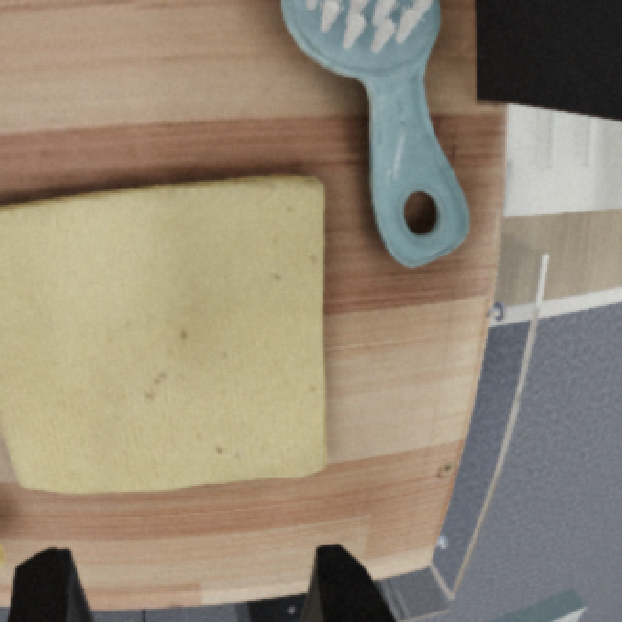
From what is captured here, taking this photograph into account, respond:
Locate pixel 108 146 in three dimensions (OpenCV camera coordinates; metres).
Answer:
(-0.054, -0.043, 0.136)

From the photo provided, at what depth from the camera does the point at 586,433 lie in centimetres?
119.0

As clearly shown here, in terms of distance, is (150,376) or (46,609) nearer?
(46,609)

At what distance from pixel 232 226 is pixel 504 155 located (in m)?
0.091

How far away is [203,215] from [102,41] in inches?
2.13

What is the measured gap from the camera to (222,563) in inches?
8.34

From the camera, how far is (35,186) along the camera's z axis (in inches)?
5.32

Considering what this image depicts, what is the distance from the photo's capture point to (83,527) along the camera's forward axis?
188 mm

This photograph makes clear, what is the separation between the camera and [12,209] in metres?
0.129

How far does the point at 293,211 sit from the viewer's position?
0.489ft

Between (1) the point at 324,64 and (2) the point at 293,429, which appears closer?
(1) the point at 324,64

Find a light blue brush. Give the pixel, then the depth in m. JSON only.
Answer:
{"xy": [370, 22], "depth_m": 0.125}

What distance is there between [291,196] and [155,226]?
0.122ft

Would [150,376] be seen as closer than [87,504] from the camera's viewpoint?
Yes

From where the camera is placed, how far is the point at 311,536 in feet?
0.709

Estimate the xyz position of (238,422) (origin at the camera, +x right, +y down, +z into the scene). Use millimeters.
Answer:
(-22, 35, 174)

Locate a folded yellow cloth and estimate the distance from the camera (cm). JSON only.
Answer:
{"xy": [199, 295], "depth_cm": 15.4}

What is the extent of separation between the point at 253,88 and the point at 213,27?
0.065 ft

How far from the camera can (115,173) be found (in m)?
0.140
